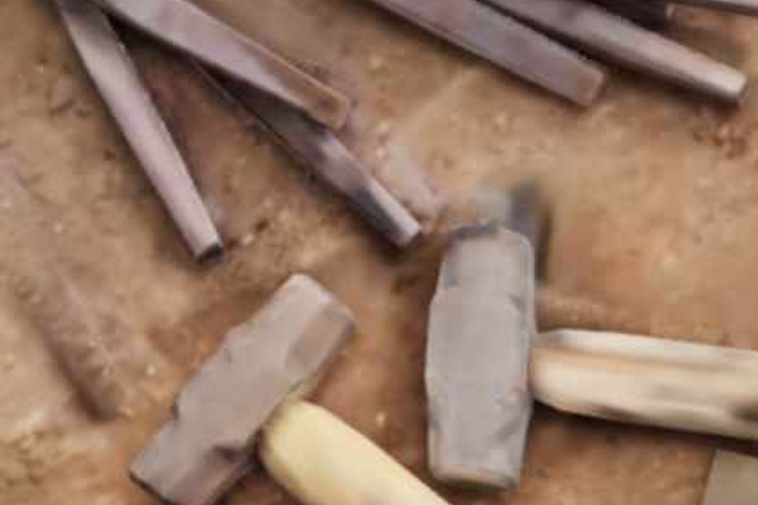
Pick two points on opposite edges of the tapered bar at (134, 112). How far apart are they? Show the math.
Physical span ≈ 1.8 cm
Endpoints: (117, 122), (153, 102)
Span in pixels = √((153 − 117)² + (122 − 102)²) = 41 px
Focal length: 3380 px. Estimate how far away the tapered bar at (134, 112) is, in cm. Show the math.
Distance = focal length × physical span ÷ span in pixels = 3380 × 1.8 ÷ 41 = 148.4 cm
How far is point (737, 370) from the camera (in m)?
1.372
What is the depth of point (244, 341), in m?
1.402
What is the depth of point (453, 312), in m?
1.391
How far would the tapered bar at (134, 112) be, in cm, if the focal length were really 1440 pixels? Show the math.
Distance = focal length × physical span ÷ span in pixels = 1440 × 1.8 ÷ 41 = 63.2 cm
